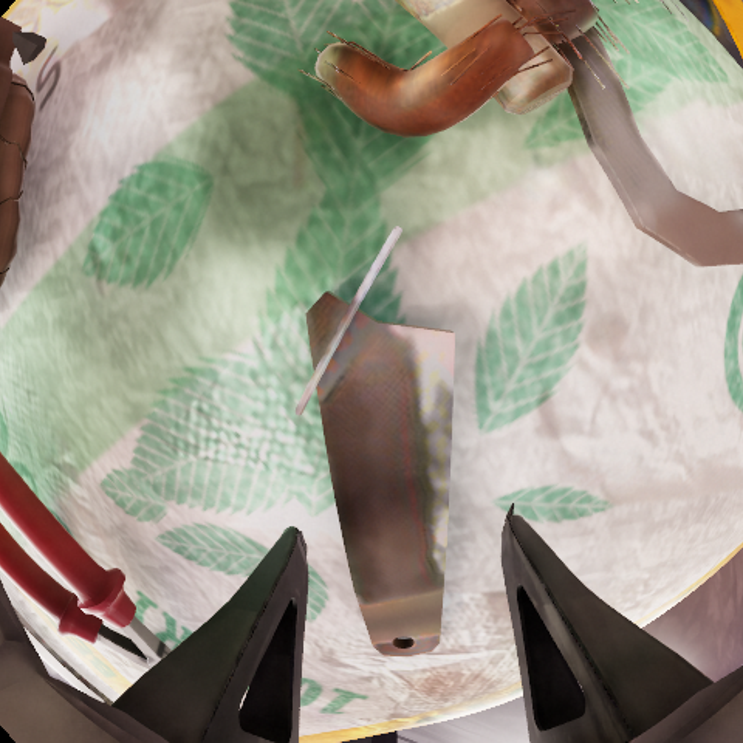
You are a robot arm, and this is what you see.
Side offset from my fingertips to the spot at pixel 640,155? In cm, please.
right: 7.0 cm
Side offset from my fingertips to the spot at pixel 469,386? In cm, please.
right: 1.9 cm
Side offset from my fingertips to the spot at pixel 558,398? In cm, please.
right: 4.6 cm
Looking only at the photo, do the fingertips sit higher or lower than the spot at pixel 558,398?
lower
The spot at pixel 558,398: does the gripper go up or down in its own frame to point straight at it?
up
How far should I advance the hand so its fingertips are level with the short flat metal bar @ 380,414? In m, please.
approximately 0.017 m
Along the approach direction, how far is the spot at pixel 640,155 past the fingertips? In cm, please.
approximately 3.8 cm
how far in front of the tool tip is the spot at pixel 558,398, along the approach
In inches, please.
approximately 0.9 in
